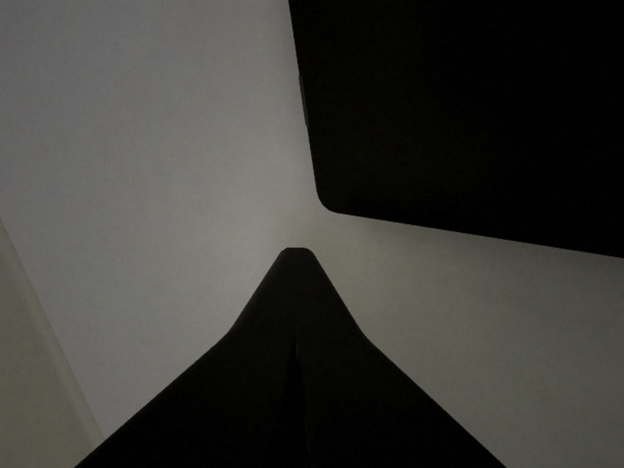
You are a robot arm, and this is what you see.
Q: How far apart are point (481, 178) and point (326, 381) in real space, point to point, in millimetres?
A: Somewhere around 73 millimetres.
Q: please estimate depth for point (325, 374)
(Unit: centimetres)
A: Roughly 7.1 centimetres from the viewpoint.
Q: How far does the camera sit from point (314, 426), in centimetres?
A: About 6.2 centimetres from the camera.
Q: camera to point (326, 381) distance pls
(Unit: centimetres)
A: Point (326, 381) sits about 7.0 centimetres away.
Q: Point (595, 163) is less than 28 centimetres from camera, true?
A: Yes
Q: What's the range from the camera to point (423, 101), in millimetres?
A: 133 millimetres or so.
